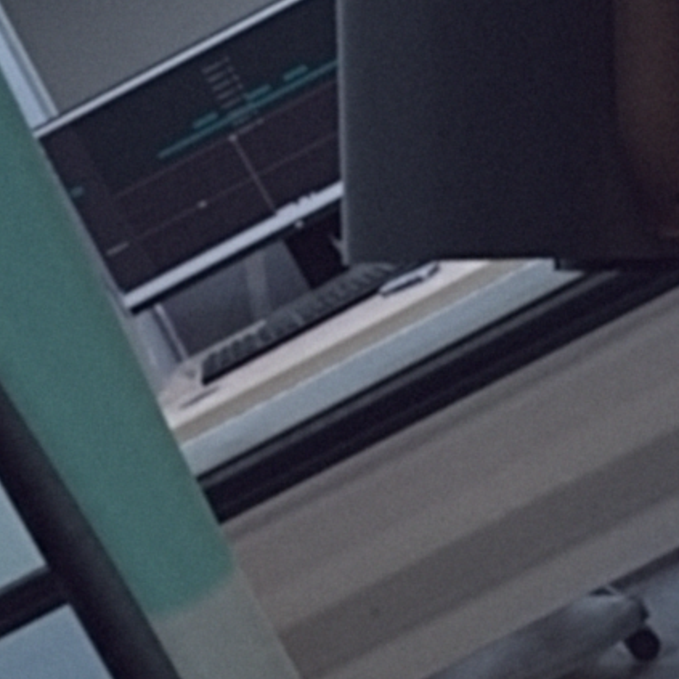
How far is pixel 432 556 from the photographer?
1.51 metres

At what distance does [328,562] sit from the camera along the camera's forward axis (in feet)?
4.93

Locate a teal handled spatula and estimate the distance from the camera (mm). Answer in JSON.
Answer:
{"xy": [65, 347], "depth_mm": 127}

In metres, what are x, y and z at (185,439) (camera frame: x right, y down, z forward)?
(-0.177, 0.114, 1.472)

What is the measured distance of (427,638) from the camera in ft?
4.99

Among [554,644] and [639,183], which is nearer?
[639,183]

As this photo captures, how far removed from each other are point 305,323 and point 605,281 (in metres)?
0.60

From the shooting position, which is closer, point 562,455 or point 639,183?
point 639,183

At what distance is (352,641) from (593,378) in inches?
16.38

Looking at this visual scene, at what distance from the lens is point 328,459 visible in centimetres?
116.2

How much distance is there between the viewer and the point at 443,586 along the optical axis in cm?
151.2

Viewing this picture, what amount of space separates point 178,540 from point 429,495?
1.38 metres

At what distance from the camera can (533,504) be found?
59.21 inches

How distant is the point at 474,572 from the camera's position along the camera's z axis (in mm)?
1512

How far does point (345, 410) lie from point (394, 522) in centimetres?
36.0

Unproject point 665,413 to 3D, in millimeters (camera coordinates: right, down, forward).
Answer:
(379, 85, 1496)

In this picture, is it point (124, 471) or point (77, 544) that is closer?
point (124, 471)

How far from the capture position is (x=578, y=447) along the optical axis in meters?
1.50
